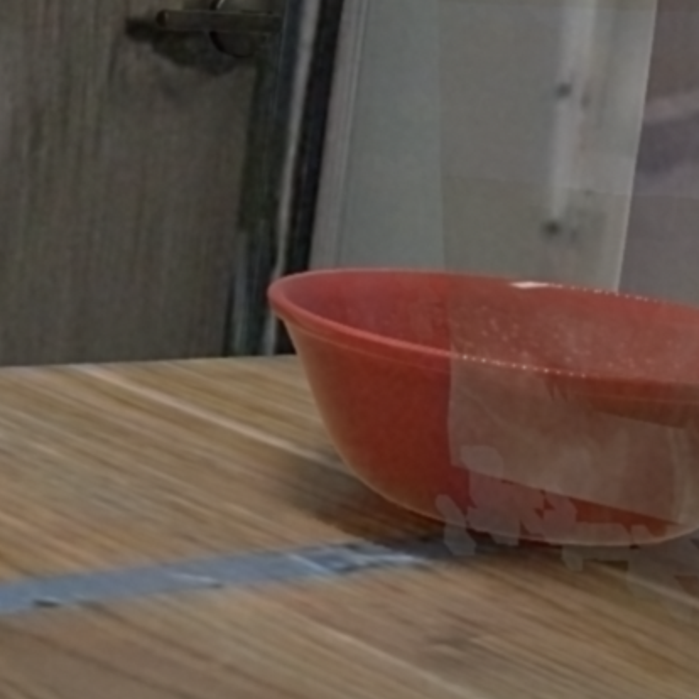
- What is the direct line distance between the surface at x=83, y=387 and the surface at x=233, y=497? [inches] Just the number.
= 5.2
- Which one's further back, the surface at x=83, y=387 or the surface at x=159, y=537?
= surface at x=83, y=387
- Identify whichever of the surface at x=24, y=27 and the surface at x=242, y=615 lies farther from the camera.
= surface at x=24, y=27
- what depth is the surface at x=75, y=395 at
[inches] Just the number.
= 26.4
